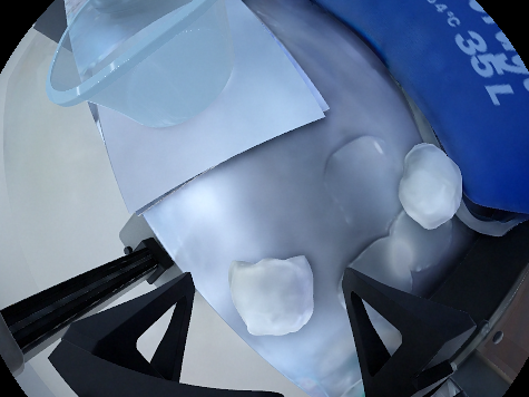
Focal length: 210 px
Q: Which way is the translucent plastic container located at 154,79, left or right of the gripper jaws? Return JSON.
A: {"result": "left"}
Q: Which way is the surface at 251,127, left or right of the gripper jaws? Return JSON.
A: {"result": "left"}
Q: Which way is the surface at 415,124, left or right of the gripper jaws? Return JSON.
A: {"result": "right"}
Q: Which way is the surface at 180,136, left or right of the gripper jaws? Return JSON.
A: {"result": "left"}
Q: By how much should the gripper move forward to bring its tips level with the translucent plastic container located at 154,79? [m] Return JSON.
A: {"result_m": 0.045}
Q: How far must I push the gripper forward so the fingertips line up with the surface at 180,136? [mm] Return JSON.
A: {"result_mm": 127}
